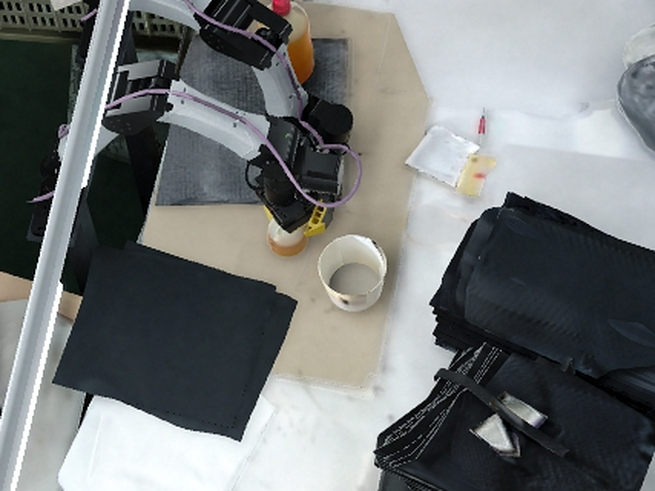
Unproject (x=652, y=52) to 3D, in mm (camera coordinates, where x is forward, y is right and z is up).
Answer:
(4725, 555, 329)

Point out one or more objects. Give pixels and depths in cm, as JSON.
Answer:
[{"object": "small cream cup", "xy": [353, 290], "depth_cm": 464.8}, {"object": "white sheet", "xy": [128, 441], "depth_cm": 455.6}, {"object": "black fabric panel", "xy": [180, 367], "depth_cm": 460.3}]

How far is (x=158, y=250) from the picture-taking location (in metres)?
4.699

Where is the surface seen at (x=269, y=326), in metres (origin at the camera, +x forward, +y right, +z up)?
(4.629, -0.098, -0.135)

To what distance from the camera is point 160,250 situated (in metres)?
4.699

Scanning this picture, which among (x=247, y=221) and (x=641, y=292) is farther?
(x=247, y=221)

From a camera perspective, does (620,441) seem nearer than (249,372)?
Yes

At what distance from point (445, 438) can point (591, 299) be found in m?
0.337

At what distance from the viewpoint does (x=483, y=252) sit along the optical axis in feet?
14.645

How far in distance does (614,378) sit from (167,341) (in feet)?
2.489

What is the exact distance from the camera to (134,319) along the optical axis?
15.238 feet

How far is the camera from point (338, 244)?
4611 millimetres

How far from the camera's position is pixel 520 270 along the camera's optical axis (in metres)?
4.448

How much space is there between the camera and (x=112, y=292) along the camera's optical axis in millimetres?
4669

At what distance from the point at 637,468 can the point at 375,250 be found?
2.010 ft

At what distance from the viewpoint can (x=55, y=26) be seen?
5345 millimetres

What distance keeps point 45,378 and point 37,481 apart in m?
0.185
